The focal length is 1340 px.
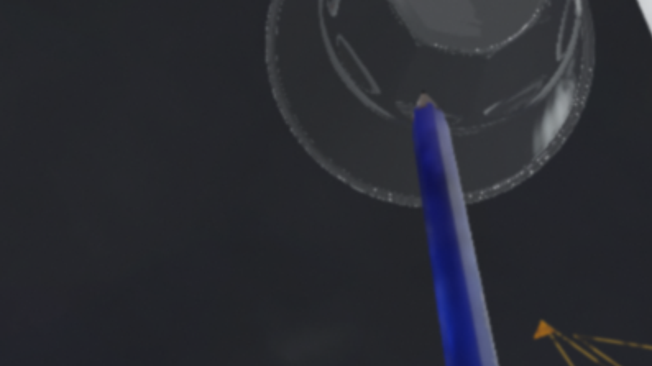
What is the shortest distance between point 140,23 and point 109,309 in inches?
4.19

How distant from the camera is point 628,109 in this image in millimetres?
434

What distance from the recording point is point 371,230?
0.464 metres

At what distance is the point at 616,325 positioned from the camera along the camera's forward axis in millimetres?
459

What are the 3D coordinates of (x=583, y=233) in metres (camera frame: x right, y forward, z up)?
(0.086, 0.450, -0.017)

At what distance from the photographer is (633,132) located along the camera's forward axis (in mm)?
436

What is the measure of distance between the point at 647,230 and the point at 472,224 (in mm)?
58

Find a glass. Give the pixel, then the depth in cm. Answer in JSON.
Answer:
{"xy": [355, 10], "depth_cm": 39.0}

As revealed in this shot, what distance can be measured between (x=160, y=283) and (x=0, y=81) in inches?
3.59

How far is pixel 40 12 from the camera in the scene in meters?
0.461

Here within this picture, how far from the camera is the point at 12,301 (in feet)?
1.625

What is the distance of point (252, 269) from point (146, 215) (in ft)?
0.138

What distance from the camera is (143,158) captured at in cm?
47.1

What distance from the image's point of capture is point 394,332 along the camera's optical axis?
0.475 metres

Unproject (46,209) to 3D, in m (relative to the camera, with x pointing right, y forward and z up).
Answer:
(-0.101, 0.484, -0.009)
